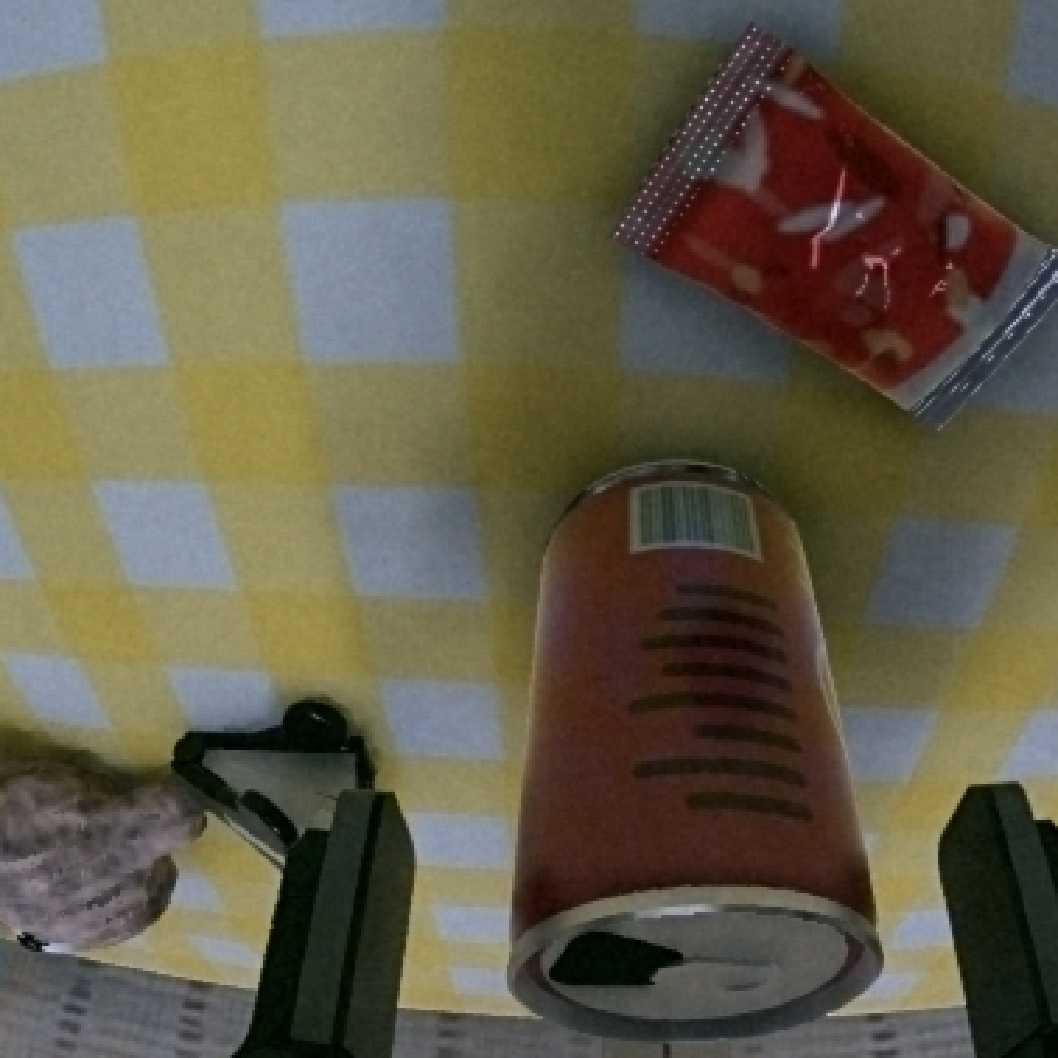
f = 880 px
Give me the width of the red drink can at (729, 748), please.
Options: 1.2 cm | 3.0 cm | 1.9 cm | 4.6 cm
4.6 cm
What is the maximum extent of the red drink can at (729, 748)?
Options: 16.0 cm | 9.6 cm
9.6 cm
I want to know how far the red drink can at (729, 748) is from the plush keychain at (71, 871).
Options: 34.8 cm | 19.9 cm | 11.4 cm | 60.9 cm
19.9 cm
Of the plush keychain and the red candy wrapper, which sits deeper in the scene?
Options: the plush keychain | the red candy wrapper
the plush keychain
